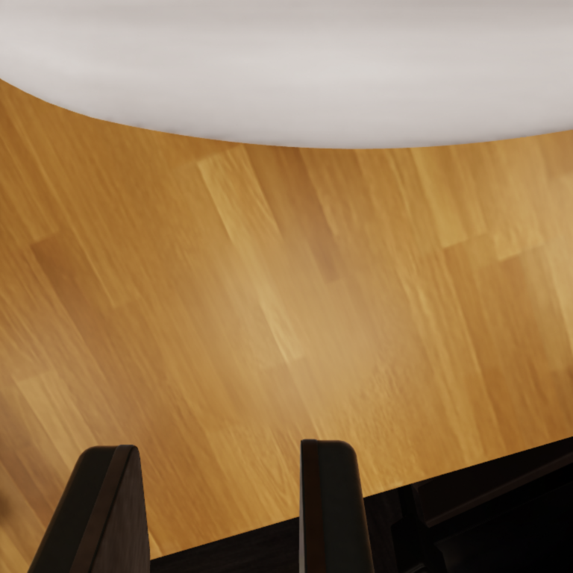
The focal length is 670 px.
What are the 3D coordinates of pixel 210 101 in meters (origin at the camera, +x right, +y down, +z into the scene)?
(-0.007, -0.018, 0.066)

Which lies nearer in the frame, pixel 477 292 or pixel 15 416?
pixel 477 292

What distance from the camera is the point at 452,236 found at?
0.374m

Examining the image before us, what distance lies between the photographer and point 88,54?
0.064 m

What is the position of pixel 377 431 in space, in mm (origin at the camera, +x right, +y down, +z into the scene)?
(57, 91, 424)

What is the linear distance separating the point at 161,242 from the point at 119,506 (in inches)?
12.45

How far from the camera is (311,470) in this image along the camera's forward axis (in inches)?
2.82

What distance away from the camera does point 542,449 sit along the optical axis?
43.12 inches

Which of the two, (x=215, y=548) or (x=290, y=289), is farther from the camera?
(x=215, y=548)

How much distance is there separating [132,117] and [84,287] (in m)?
0.338

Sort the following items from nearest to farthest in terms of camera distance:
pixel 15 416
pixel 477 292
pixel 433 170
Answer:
pixel 433 170
pixel 477 292
pixel 15 416

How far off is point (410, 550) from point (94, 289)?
0.340m

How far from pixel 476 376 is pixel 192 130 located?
1.202ft

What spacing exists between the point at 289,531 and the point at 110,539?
140.1 cm

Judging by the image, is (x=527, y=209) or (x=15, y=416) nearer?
(x=527, y=209)

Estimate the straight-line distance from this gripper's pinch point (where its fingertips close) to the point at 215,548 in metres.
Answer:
1.428

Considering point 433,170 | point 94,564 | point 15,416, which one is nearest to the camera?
point 94,564

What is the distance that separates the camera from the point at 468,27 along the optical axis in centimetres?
6.1

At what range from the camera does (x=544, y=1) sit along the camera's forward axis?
60 millimetres

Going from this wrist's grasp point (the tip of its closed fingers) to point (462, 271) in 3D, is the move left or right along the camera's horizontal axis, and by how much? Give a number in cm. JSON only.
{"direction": "right", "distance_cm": 10.8}

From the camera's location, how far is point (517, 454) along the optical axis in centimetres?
111.8

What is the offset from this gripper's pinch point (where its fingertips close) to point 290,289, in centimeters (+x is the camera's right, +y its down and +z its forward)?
(1.0, -2.6, 30.5)

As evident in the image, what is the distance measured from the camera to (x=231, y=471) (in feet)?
1.440

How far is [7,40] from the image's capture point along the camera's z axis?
0.208ft

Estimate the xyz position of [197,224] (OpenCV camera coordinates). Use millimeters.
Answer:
(-50, -34, 375)

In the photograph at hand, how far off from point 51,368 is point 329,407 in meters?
0.173

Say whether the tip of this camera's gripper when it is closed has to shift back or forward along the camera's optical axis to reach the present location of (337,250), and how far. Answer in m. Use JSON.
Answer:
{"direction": "forward", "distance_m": 0.295}
